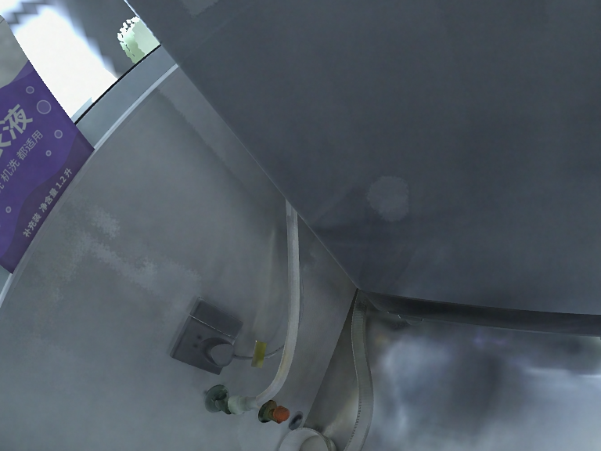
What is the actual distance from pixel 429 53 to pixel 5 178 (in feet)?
1.19

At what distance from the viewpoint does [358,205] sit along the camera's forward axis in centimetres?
28.8

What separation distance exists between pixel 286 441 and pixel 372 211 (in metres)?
0.53

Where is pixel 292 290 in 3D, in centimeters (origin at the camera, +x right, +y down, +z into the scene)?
(-1.0, 8.1, 37.2)

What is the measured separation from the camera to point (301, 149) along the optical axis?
25.0cm

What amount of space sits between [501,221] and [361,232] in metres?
0.15

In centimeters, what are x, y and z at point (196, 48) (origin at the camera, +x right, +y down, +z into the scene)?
(-7.9, -13.4, 18.9)

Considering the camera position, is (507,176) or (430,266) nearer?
(507,176)

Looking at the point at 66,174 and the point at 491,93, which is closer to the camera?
the point at 491,93

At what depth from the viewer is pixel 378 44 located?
0.14 metres

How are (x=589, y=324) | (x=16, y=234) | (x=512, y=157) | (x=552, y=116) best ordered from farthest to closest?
(x=589, y=324)
(x=16, y=234)
(x=512, y=157)
(x=552, y=116)

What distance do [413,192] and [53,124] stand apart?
0.37 metres

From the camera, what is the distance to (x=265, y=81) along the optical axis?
0.20 metres

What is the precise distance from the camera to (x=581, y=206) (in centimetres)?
15.9

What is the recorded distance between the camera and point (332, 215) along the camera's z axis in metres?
0.32

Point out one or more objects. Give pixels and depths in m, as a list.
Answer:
- grey wall socket (196, 348): 0.355 m
- ribbed hose (362, 385): 0.548 m

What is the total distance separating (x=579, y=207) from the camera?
0.16m

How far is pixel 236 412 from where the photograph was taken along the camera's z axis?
351 millimetres
